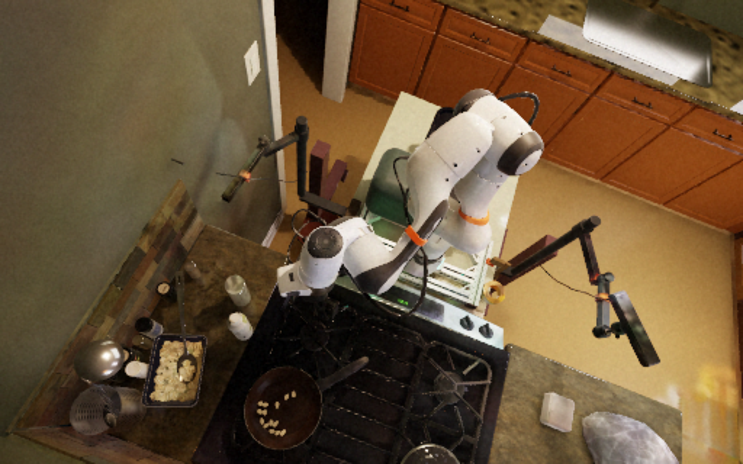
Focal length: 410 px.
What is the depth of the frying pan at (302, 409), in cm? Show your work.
Physical size ≈ 16.8 cm
Edges: (273, 369), (322, 407)
Size in pixels = √((322 − 273)² + (407 − 369)²) = 62 px
Depth = focal length × physical size ÷ size in pixels = 410 × 16.8 ÷ 62 = 111.1 cm
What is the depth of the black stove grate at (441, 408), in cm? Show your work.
Physical size ≈ 22.0 cm
Edges: (409, 400), (481, 419)
Size in pixels = √((481 − 409)² + (419 − 400)²) = 74 px
Depth = focal length × physical size ÷ size in pixels = 410 × 22.0 ÷ 74 = 121.9 cm
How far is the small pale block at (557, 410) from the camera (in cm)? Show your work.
Physical size ≈ 9.6 cm
Edges: (554, 429), (560, 396)
Size in pixels = √((560 − 554)² + (429 − 396)²) = 34 px
Depth = focal length × physical size ÷ size in pixels = 410 × 9.6 ÷ 34 = 115.8 cm
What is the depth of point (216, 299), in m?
1.25
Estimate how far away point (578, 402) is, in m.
1.30
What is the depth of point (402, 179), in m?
1.36
